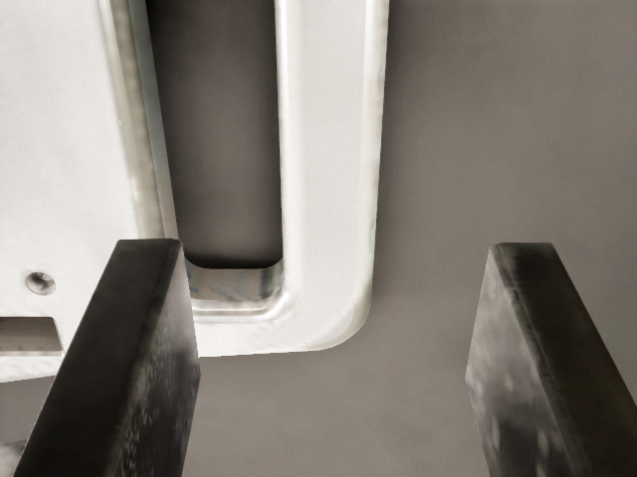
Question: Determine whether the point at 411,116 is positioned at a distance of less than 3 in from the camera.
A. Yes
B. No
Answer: B

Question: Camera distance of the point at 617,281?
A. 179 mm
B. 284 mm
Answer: A

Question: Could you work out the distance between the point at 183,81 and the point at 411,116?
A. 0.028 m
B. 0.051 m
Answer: B

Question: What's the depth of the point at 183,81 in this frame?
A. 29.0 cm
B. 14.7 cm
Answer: B

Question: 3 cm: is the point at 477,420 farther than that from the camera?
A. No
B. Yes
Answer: B

